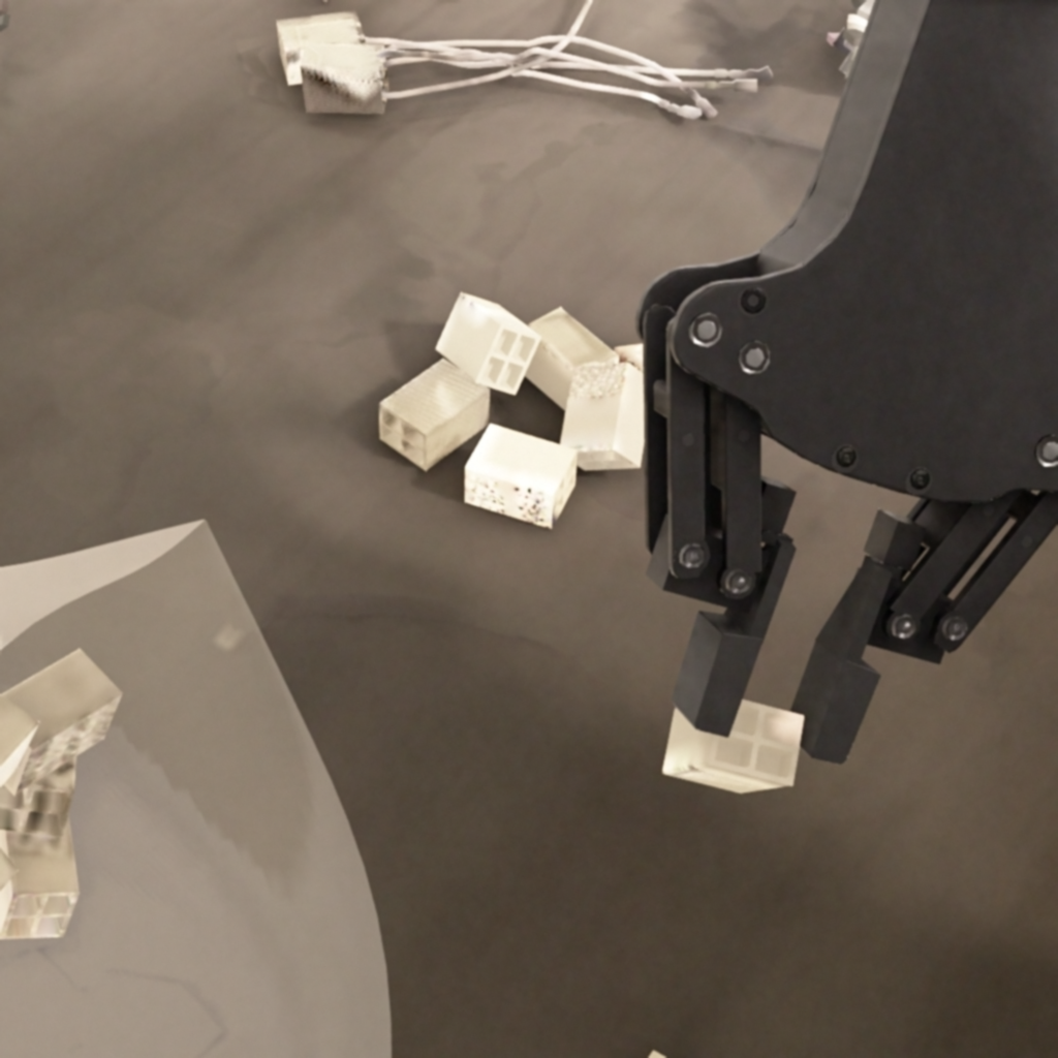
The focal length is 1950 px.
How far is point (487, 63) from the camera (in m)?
0.632
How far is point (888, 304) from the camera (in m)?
0.340
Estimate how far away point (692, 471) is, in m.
0.344
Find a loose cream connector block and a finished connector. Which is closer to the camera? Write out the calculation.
Loose cream connector block: pixel (433, 429), depth: about 50.7 cm
Finished connector: pixel (348, 69), depth: about 60.5 cm
Compare the depths: 50.7 < 60.5
Answer: loose cream connector block
